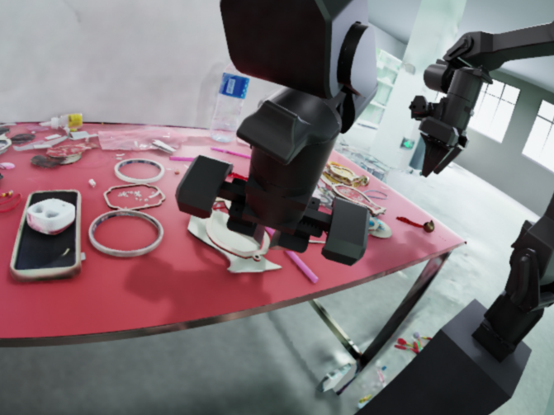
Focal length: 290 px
farther from camera (the white block @ <51, 221> vs the gold-rimmed ornament @ <342, 171>): The gold-rimmed ornament
farther from camera (pixel <4, 202> vs the clear water bottle @ <225, 110>): The clear water bottle @ <225, 110>
farther from camera (pixel <21, 339> vs the small glue bottle @ <68, 121>): The small glue bottle @ <68, 121>
farther from camera (pixel <352, 294> vs pixel <300, 18>): Pixel <352, 294>
farther from camera (pixel <443, 294> vs pixel <167, 306>): Pixel <443, 294>
